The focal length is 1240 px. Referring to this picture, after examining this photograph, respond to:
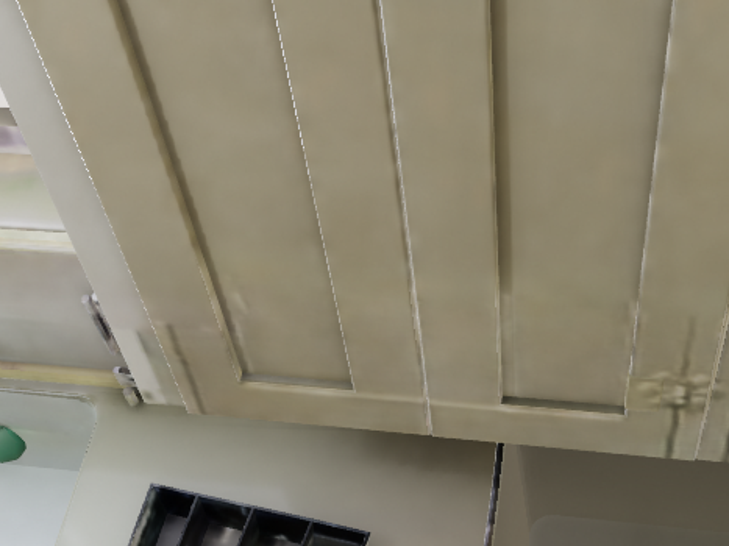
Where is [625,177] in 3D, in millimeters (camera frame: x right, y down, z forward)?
(157, -57, 760)

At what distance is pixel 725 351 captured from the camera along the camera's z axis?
86.4 centimetres

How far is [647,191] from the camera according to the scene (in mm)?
766

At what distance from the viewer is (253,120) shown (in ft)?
2.555

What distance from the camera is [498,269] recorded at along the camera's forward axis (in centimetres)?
84.8

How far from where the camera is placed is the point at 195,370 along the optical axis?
1000 mm

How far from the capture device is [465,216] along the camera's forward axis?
0.798 metres

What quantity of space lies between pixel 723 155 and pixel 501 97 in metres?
0.131

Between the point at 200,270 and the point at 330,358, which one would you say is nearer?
the point at 200,270

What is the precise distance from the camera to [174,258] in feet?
2.911

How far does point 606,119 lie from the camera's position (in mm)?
727

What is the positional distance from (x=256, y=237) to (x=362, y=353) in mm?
134

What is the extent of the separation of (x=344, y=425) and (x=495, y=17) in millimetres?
441

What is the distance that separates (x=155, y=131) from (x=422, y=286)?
0.689ft

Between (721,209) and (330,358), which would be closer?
(721,209)

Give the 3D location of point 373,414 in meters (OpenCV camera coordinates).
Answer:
(0.008, 0.115, 1.005)

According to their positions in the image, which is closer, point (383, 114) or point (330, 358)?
point (383, 114)
